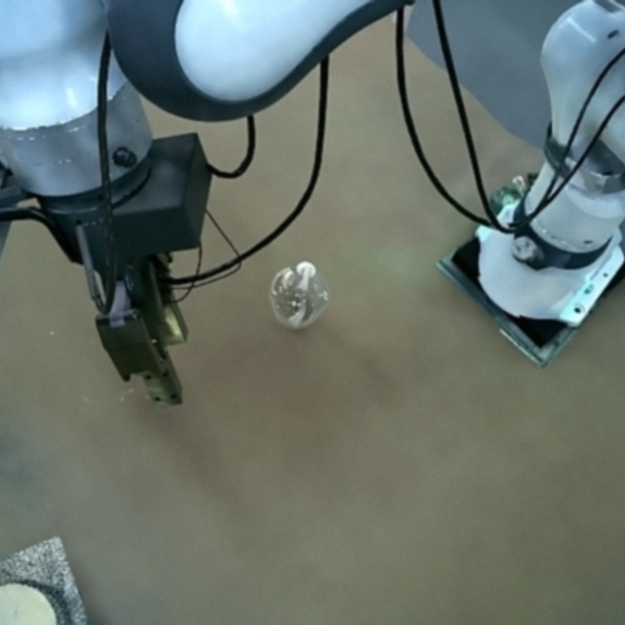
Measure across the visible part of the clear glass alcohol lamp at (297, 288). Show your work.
Real size ~ 7.7 cm
Opposite edges: (290, 267), (309, 325)
Apparent size = sqrt((309 - 290)**2 + (325 - 267)**2) = 61 px
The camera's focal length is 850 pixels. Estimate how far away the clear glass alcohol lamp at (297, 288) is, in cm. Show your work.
Depth = focal length * real size / apparent size = 850 * 7.7 / 61 = 107.3 cm
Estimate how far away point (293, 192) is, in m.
1.193
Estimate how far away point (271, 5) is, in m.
0.379
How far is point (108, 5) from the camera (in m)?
0.381
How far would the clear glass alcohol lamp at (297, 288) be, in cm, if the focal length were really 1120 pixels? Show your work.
Depth = focal length * real size / apparent size = 1120 * 7.7 / 61 = 141.4 cm
